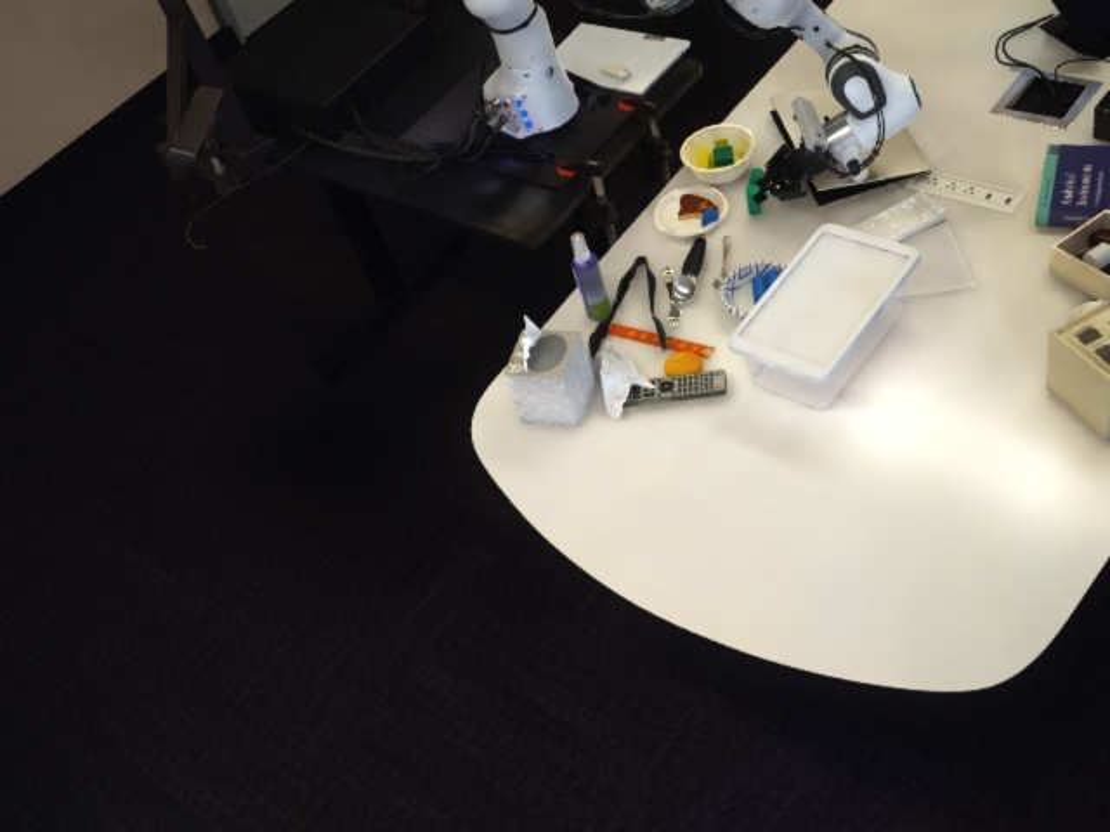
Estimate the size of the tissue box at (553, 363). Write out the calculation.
Actual span ≈ 18.0 cm
Endpoints: (536, 424), (563, 331)
Apparent span = √((563 − 536)² + (424 − 331)²) = 97 px
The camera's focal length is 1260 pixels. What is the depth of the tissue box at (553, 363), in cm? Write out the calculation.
Distance = focal length × actual span ÷ apparent span = 1260 × 18.0 ÷ 97 = 233.8 cm
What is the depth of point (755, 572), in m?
1.958
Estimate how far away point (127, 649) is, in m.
3.143
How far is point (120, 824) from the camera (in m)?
2.814
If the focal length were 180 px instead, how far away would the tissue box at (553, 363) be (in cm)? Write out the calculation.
Distance = focal length × actual span ÷ apparent span = 180 × 18.0 ÷ 97 = 33.4 cm
